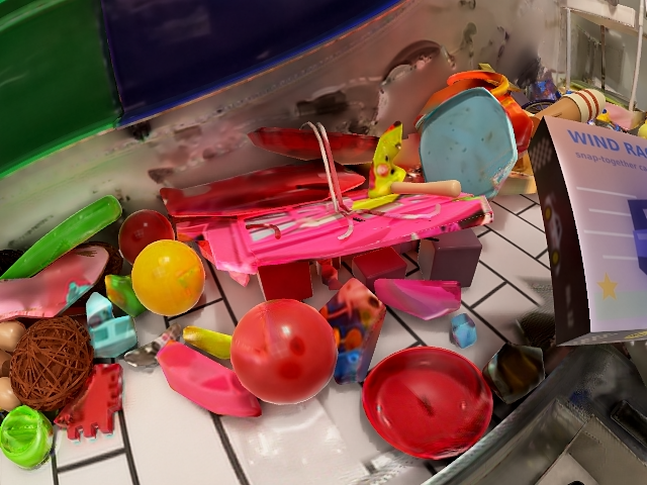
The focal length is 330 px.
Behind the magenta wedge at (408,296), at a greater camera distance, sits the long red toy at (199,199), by 7.8 cm.
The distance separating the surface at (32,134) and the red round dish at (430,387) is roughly 36.3 cm.
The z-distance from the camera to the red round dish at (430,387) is 20.3 cm.
